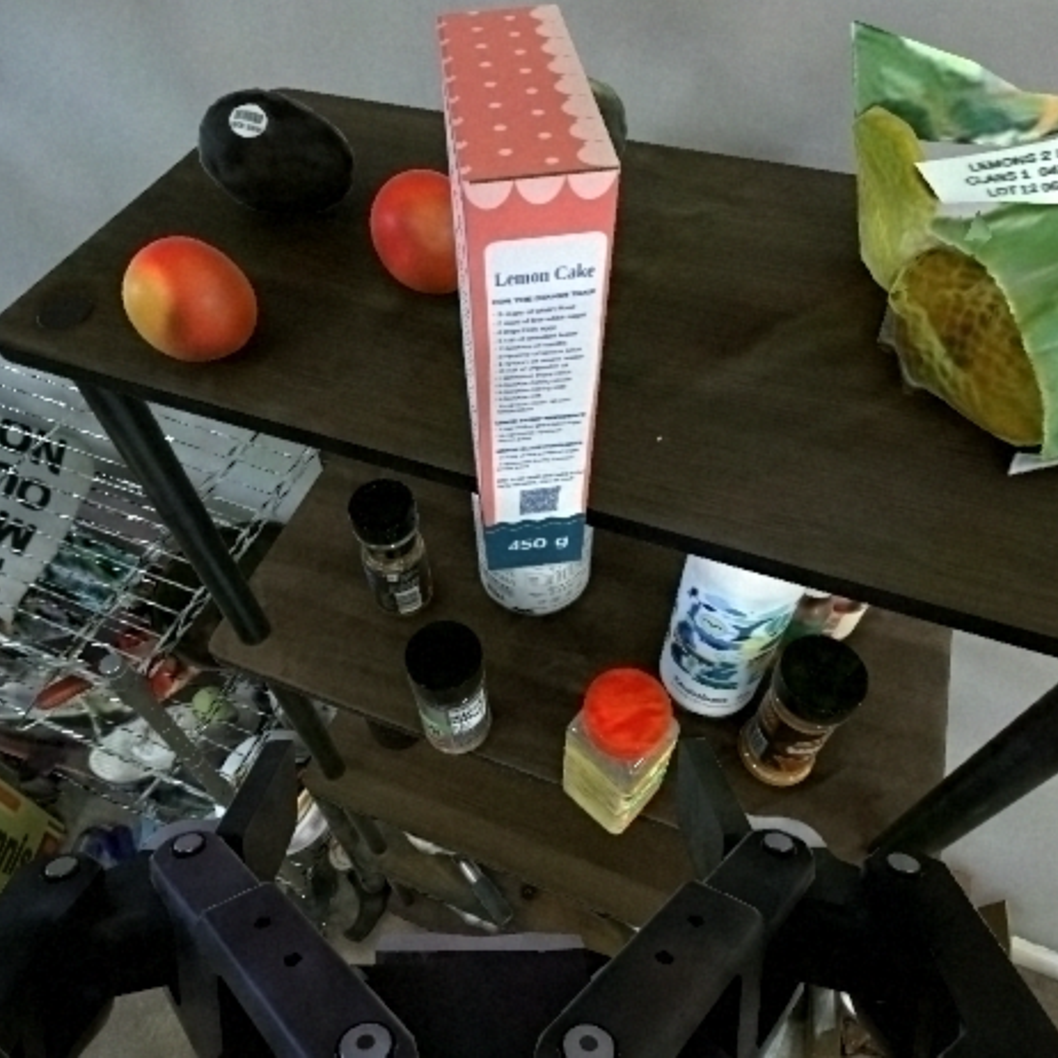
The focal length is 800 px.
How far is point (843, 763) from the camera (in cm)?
61.1
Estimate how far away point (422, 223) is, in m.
0.382
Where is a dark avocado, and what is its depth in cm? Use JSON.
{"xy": [273, 129], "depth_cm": 42.4}
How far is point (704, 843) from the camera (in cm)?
15.6
